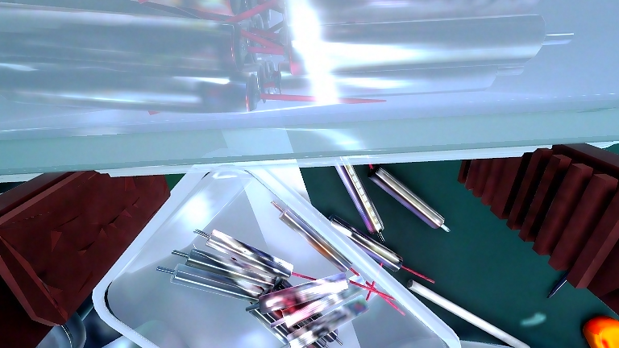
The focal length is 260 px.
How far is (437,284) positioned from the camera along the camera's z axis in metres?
0.20

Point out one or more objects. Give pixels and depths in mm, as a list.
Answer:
- silver cylinder [184,273]: 159 mm
- thin white rod [419,288]: 191 mm

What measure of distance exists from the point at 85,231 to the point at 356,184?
0.452ft

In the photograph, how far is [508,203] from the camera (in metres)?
0.06

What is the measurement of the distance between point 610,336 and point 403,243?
0.562 ft

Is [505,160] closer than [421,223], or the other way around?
[505,160]

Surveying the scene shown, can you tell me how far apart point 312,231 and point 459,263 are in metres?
0.12

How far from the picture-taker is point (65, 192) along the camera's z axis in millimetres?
47

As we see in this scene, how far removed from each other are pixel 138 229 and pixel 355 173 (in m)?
0.13

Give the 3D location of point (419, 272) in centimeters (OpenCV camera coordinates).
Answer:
(8.2, 7.4, 19.5)

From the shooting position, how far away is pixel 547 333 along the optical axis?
0.21 meters

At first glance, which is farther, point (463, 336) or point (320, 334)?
point (463, 336)

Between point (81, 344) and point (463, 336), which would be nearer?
point (81, 344)

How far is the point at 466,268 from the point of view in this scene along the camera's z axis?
195 millimetres

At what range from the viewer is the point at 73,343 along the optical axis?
0.14 meters

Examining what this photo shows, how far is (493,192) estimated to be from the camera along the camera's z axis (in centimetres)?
6.7

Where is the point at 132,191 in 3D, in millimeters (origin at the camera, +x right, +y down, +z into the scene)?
(-44, 4, 65)

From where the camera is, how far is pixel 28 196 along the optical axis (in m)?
0.04
